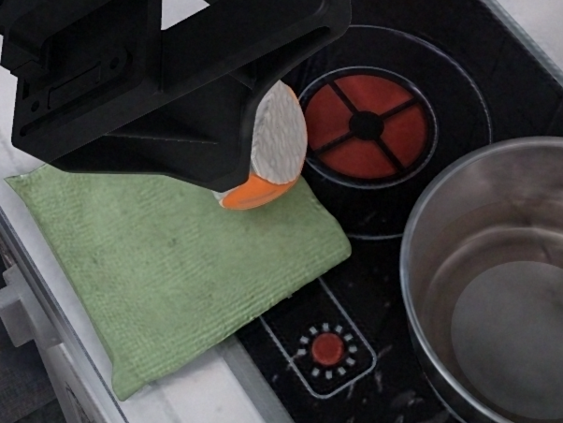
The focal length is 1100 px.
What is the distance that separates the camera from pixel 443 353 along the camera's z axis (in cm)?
41.9

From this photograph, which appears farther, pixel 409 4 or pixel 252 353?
pixel 409 4

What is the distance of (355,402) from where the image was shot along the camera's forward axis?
16.12 inches

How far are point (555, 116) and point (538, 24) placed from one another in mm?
54

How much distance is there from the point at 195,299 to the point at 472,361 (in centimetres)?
10.7

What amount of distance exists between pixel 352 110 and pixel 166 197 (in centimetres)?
9.2

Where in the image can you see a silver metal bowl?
[538,353]

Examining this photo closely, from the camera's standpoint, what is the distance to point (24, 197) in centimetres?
44.6

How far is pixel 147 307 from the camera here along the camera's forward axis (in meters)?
0.42

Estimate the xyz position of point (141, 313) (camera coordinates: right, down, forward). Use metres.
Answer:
(-0.053, 0.039, 0.417)

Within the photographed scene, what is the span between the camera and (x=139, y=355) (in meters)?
0.41

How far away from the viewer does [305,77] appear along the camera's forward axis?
482 millimetres

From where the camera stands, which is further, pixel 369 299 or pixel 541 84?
pixel 541 84

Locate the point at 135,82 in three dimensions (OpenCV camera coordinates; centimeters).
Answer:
(-3.6, -3.1, 26.9)

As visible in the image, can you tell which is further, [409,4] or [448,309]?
[409,4]

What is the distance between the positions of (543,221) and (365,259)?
73 millimetres

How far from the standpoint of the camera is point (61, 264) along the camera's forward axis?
43.7cm

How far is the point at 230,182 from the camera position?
1.162 ft
